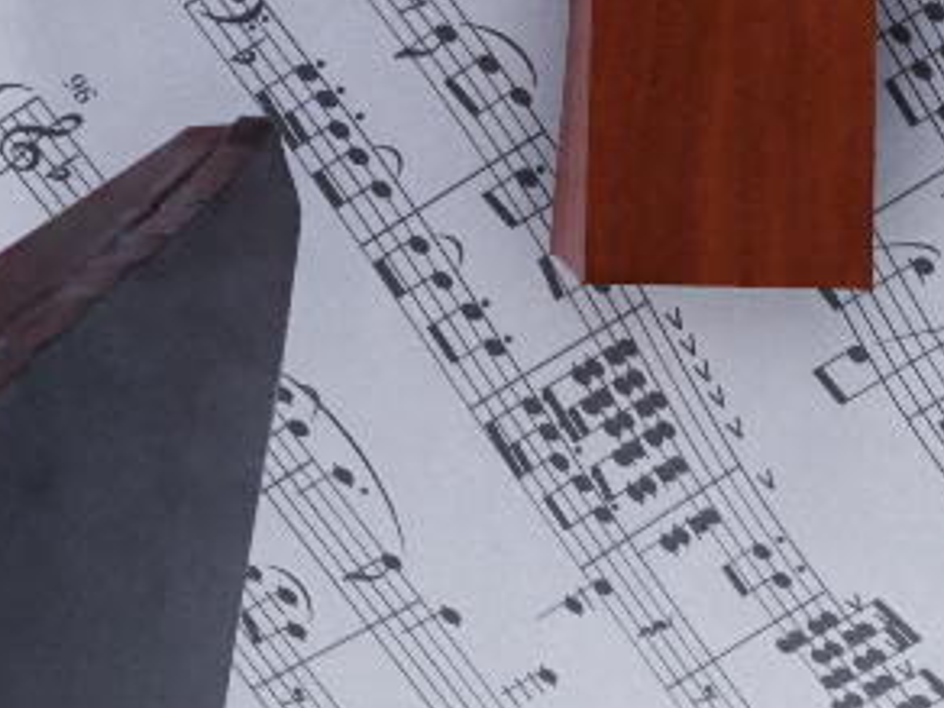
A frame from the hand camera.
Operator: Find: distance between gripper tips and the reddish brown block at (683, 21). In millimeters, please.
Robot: About 37 mm.
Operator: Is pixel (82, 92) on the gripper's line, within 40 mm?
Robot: no
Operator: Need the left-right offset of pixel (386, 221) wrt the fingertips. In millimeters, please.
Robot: About 30 mm left, I think.
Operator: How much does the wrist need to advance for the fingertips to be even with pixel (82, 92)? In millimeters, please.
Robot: Roughly 30 mm.
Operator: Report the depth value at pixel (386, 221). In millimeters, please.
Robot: 199 mm or so.
